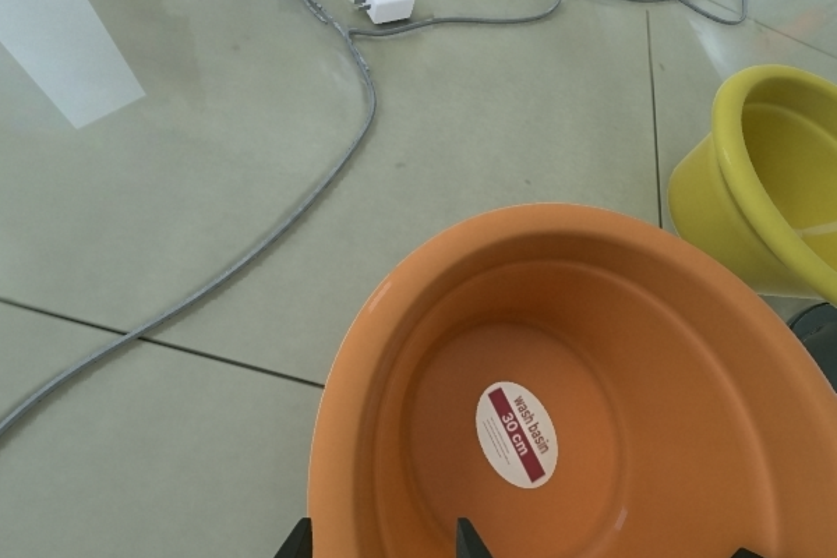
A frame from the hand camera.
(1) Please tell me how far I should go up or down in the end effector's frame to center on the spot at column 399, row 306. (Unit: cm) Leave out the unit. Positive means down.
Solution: -3.8
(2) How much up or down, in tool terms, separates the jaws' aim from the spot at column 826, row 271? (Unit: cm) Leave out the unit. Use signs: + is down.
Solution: -2.8
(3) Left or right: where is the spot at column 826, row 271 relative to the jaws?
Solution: right
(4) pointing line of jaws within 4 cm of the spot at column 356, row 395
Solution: Yes.
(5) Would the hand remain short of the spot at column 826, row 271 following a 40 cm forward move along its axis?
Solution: No.
